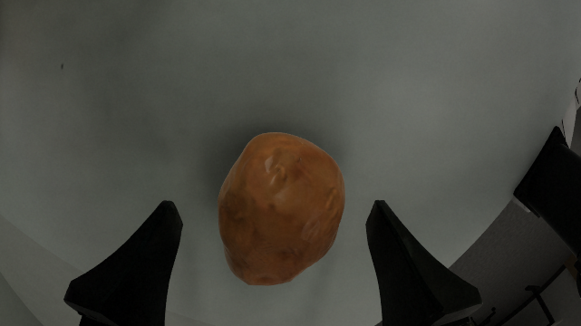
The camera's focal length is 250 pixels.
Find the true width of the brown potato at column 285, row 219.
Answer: About 2.2 in.
